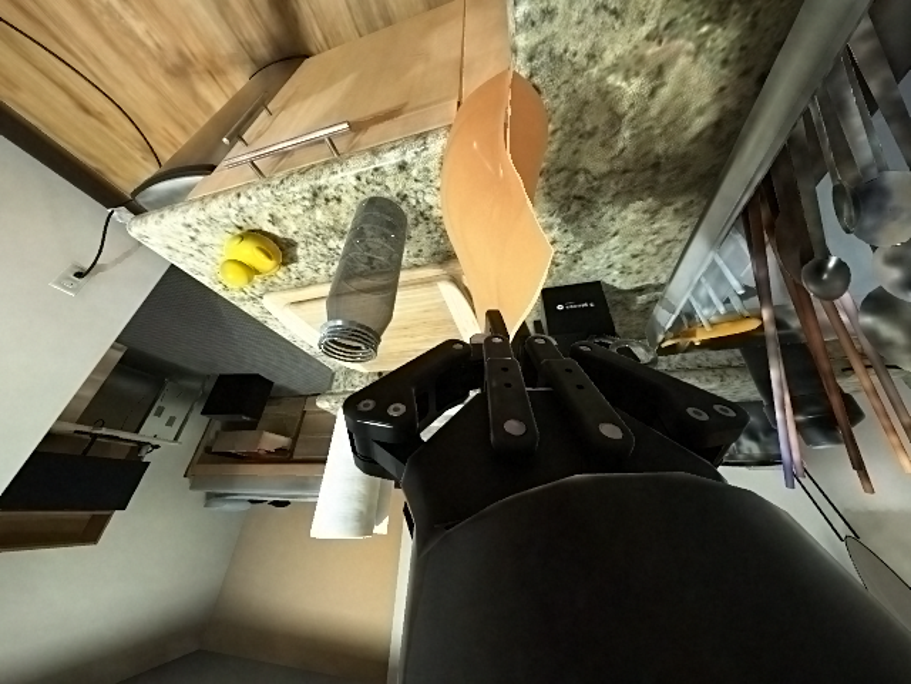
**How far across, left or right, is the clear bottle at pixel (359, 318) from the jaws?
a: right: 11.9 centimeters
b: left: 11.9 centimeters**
b

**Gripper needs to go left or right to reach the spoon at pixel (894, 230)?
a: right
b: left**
a

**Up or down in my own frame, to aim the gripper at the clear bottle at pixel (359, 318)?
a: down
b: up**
a

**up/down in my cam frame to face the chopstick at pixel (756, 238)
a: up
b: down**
a

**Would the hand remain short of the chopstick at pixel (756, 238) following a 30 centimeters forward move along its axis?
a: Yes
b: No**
b

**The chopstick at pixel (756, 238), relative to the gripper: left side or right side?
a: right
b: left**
a

